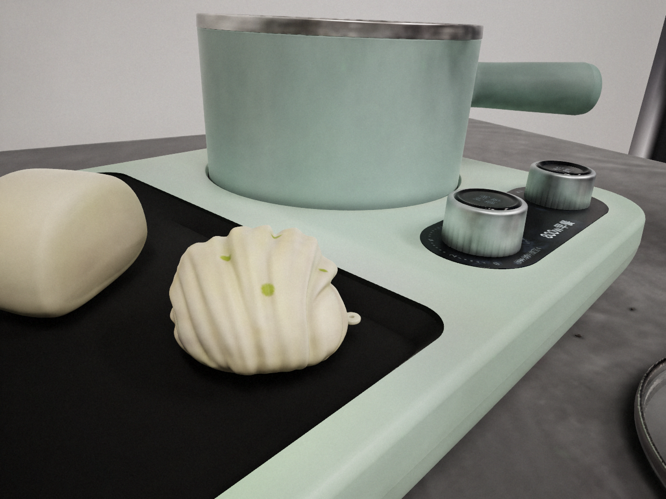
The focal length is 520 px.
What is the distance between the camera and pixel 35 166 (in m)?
0.51

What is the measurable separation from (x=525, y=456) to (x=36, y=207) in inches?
7.34

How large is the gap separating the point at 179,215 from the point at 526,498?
19.4 cm

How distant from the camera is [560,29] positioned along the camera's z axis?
0.98 m

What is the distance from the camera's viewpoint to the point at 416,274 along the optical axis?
19.6 cm

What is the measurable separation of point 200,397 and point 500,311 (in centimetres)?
9.9

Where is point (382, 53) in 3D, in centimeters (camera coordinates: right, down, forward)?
(2.2, -8.7, 23.1)

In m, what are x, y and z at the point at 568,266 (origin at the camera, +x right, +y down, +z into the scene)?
(0.094, 0.007, 0.208)

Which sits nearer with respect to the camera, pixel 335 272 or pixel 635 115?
pixel 335 272

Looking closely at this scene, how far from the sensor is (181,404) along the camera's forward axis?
0.469ft

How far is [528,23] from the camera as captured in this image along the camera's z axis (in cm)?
93.0

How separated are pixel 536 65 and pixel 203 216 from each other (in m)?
0.21

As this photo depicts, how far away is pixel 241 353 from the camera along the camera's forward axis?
135mm

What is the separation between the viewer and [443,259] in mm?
210

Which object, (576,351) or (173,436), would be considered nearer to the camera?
(173,436)

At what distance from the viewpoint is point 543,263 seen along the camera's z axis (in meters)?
0.21

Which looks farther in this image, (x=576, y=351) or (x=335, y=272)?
(x=576, y=351)
